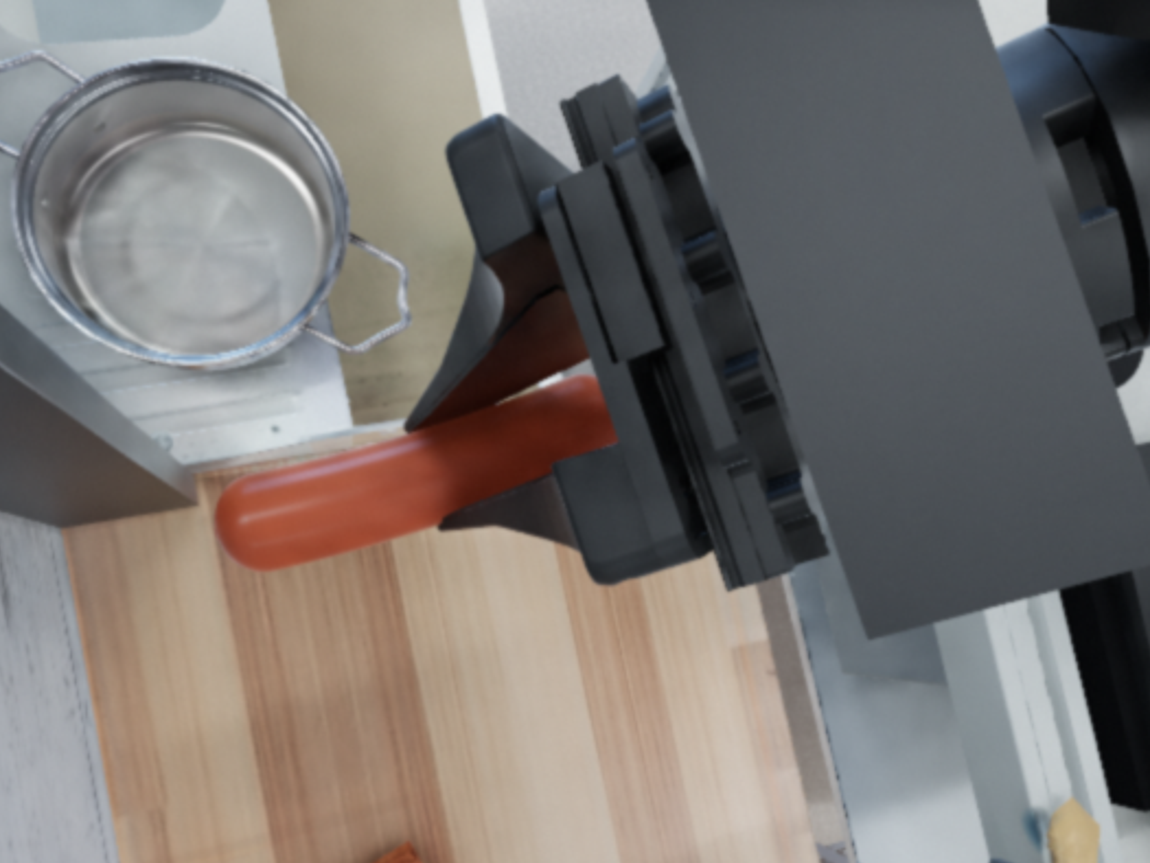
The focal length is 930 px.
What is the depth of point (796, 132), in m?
0.08
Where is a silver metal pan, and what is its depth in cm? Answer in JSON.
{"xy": [136, 204], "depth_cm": 30.9}
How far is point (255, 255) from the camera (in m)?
0.32
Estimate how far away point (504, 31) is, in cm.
91.7
